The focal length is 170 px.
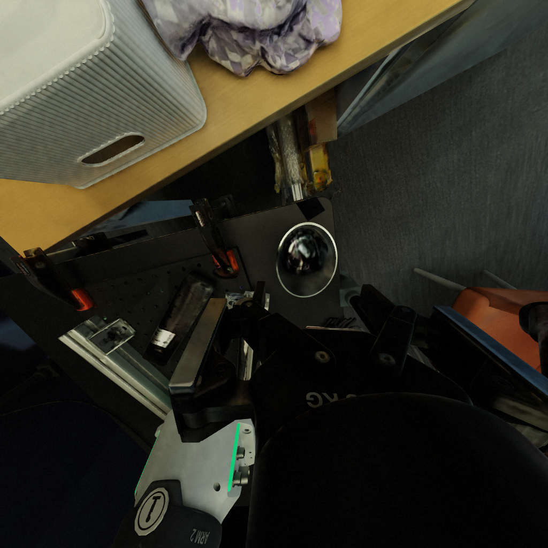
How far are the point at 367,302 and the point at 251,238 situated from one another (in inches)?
6.88

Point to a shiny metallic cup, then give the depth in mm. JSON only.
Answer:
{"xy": [304, 258], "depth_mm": 265}

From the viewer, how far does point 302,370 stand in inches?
2.85

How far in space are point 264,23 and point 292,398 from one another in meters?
0.349

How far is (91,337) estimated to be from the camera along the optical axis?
27.7 centimetres

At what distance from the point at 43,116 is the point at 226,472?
47.5 cm

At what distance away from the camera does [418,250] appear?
3.605 ft

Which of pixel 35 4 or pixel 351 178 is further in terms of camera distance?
pixel 351 178

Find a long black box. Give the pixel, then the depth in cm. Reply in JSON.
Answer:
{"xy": [158, 350], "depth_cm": 29.6}

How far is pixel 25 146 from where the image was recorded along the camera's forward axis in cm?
19.6

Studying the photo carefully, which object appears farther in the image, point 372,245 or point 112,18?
point 372,245

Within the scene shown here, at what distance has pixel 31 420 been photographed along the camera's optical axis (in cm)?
105.6

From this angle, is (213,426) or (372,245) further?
(372,245)

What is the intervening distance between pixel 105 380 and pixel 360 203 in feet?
4.080

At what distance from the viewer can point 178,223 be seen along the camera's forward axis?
106.9 centimetres

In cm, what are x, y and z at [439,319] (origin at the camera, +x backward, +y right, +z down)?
(-10.2, 9.6, 2.7)

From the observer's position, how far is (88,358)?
0.291m

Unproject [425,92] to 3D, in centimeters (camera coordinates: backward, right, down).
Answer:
(-80.2, 69.6, -83.6)

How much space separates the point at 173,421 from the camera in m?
0.286
